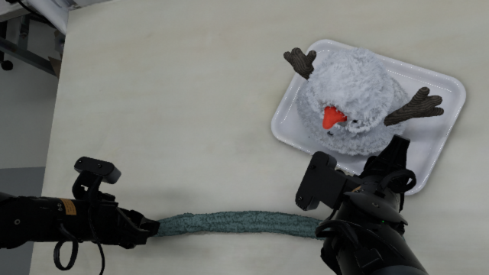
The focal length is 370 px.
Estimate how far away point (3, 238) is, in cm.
40.6
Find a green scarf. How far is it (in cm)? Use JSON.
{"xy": [175, 226], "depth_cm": 64.8}
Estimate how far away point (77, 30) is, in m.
0.909
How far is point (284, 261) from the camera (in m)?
0.598
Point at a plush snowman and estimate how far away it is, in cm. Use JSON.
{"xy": [357, 116], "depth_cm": 44.6}
